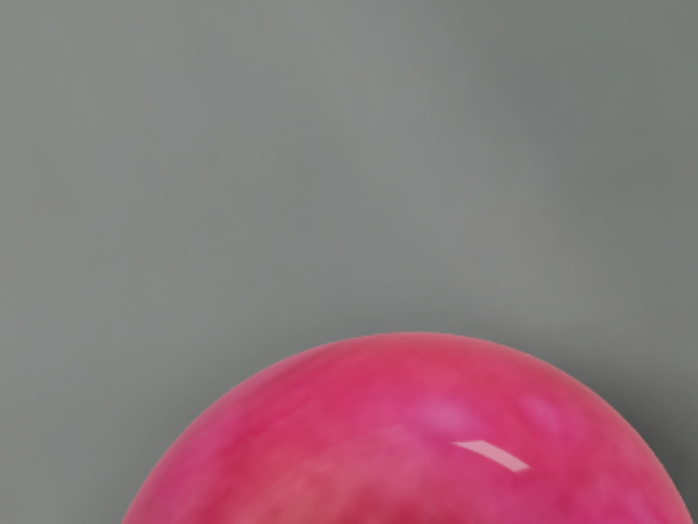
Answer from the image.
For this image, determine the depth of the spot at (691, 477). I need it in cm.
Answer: ~19.9 cm
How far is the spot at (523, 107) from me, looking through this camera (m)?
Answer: ~0.218 m
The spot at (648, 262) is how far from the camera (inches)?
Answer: ~8.2 in
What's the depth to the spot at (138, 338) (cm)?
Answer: ~20.9 cm
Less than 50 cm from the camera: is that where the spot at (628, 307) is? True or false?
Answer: true
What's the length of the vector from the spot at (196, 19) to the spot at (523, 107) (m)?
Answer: ~0.065 m
